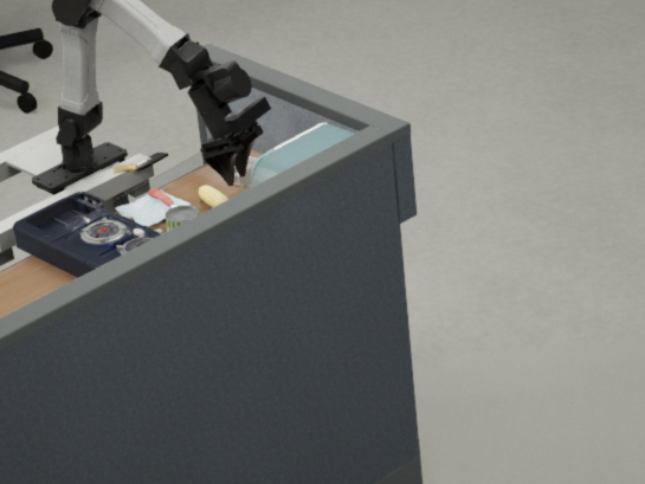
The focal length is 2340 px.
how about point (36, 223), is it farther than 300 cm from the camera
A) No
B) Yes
B)
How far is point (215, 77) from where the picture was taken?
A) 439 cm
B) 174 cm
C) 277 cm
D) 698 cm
A)
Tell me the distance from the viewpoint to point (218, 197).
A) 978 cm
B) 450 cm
B)
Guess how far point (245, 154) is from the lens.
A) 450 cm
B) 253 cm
A)
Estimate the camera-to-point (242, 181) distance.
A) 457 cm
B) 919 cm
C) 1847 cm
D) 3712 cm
A)
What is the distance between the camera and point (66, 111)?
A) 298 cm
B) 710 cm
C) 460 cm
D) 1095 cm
C)
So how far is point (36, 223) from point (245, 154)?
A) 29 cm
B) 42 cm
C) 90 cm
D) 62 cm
B)
